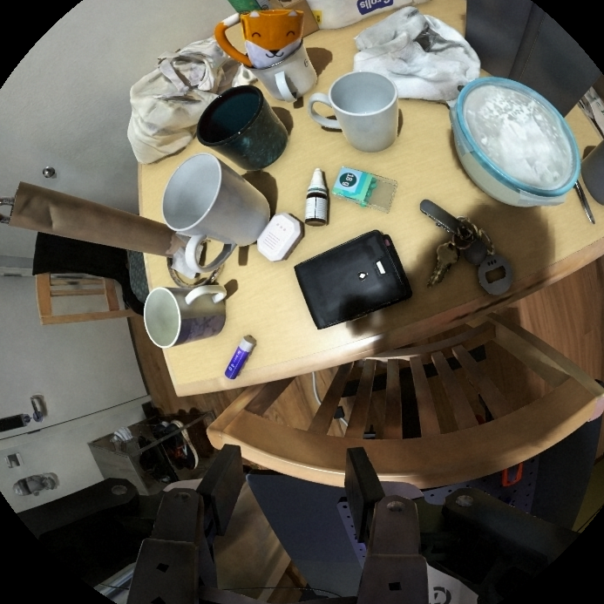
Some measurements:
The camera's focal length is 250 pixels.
camera-to-brown cardboard tube at pixel column 44, row 202 distance: 13.2 cm
range to the large white mug at pixel column 202, row 191: 28.6 cm
the black wallet at pixel column 359, row 276/the spot at column 155, row 298 farther from lens: The spot at column 155, row 298
the chair at pixel column 564, row 414 observed depth: 13.2 cm
range to the spot at column 129, row 407: 136.6 cm
closer to camera (the spot at column 447, row 71 vs the spot at column 138, row 98): The spot at column 447, row 71
